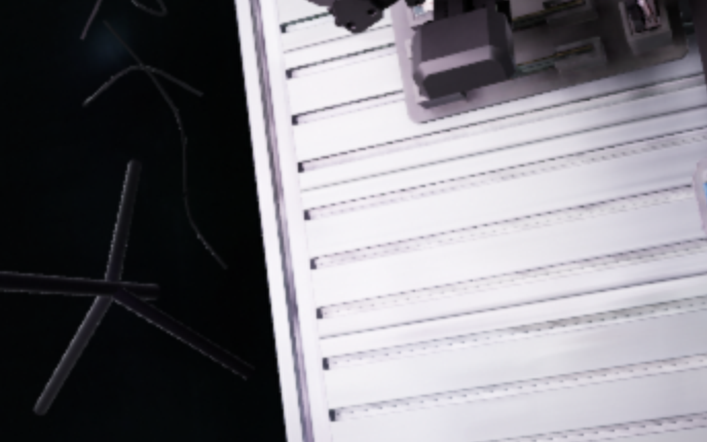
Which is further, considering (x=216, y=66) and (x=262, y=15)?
(x=216, y=66)

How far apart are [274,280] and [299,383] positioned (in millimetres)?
85

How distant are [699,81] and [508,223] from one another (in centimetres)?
17.8

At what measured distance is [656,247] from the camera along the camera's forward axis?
745mm

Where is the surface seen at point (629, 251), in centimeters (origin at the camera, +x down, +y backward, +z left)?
(2.3, -75.1, -20.1)

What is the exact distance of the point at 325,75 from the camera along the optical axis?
857 mm

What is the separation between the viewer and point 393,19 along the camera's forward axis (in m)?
0.832

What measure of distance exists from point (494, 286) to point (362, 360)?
121 mm

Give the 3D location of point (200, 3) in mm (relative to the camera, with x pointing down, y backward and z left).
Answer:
(-392, -1891, 274)

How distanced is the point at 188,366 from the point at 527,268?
114.0 centimetres

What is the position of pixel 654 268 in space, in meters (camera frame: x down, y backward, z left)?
(0.034, -0.743, -0.217)

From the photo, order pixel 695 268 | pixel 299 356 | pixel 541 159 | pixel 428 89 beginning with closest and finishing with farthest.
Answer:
pixel 428 89 → pixel 695 268 → pixel 541 159 → pixel 299 356

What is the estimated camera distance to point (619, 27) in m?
0.763

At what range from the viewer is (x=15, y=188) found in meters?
1.994

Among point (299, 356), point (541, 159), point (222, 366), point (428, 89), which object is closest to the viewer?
point (428, 89)

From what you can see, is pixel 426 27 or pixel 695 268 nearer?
pixel 426 27

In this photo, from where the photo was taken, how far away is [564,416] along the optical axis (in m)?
0.757

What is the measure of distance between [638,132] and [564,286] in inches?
4.98

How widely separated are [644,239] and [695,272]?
0.043m

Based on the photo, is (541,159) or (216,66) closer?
(541,159)

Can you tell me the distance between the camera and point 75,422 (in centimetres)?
189.1

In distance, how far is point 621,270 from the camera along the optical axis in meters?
0.752

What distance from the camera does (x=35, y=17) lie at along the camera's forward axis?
2.021 metres
